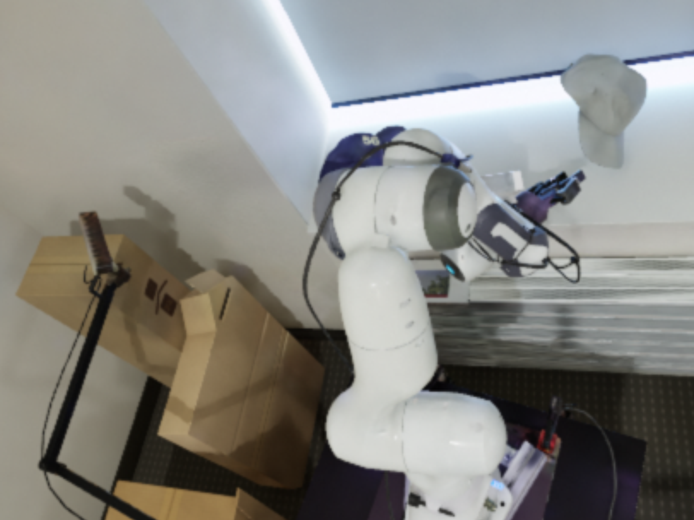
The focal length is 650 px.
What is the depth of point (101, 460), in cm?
218.7
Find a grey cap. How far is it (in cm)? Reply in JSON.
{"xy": [623, 91], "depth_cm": 133.0}
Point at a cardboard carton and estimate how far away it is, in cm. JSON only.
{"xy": [240, 370], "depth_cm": 177.3}
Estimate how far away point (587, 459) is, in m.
1.19
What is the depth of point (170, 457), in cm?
231.0
